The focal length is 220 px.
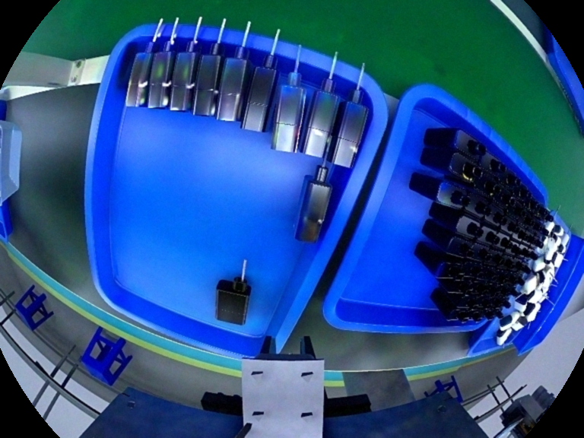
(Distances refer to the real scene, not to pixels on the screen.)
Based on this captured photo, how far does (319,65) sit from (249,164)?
122mm

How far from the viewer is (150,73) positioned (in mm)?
149

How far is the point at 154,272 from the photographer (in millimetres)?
266

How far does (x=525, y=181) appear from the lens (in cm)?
20.7

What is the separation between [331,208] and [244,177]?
9.6 centimetres

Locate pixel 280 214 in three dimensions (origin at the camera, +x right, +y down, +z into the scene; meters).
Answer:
(-0.012, -0.005, 0.241)

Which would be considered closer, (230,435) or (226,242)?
(230,435)

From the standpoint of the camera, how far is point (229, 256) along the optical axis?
25.8cm

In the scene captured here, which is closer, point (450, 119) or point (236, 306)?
point (450, 119)

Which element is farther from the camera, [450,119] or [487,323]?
[487,323]

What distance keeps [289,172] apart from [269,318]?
8.04 inches

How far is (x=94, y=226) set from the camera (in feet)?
0.687

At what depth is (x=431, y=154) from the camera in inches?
7.88

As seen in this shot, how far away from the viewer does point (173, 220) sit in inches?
9.47

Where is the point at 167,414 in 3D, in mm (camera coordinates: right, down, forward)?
(-51, 79, 54)

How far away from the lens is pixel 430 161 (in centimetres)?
20.1

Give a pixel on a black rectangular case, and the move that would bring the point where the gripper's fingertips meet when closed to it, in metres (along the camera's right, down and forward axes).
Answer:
(233, 303), offset (-0.069, 0.007, 0.113)

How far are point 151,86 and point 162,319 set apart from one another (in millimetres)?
310
